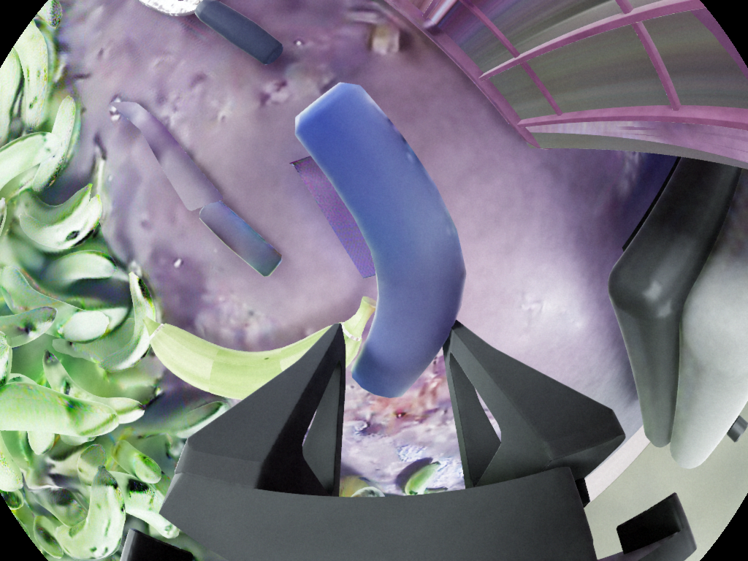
<question>how far sideways is the peeler from the tool tip
Give it in centimetres.</question>
<answer>10.5 to the left</answer>
<question>Say how far the tool tip is from the pink-purple crate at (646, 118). Give it in centimetres. Number only.</question>
<answer>14.5</answer>
<question>Which way should I jog the tool to line it up with the knife, left or right?</question>
<answer>left</answer>
